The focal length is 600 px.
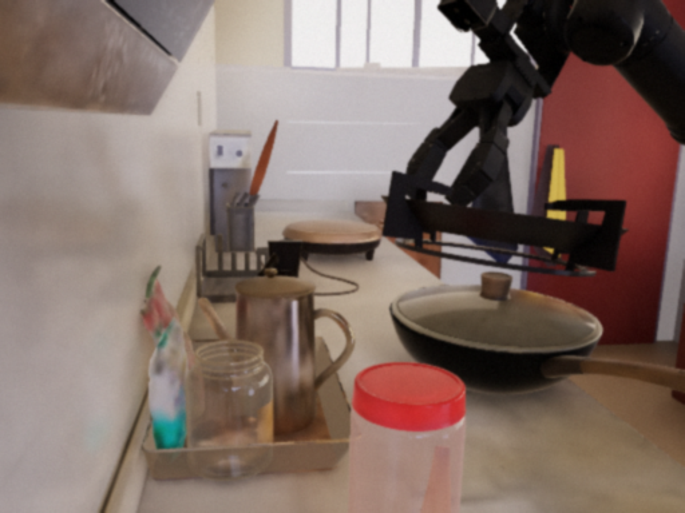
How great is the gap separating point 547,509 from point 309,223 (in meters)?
1.407

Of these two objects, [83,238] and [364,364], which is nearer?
[83,238]

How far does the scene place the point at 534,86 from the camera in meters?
0.698

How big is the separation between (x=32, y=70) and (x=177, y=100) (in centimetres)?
111.7

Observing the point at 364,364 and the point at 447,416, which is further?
the point at 364,364

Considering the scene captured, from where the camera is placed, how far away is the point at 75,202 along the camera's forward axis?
471mm

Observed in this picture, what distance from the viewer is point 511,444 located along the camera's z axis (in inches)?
30.38

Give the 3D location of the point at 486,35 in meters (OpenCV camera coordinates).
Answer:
(0.165, -0.253, 0.687)

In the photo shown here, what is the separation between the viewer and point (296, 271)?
0.892m

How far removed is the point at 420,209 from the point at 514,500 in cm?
34.8

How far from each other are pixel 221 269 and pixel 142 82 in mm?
1313

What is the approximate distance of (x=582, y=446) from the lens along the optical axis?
76.9 centimetres

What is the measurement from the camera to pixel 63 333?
43.7 centimetres

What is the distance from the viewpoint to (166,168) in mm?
1023

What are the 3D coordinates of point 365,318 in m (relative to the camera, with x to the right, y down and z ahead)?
(0.050, 0.133, 1.285)

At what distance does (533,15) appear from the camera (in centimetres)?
69.4
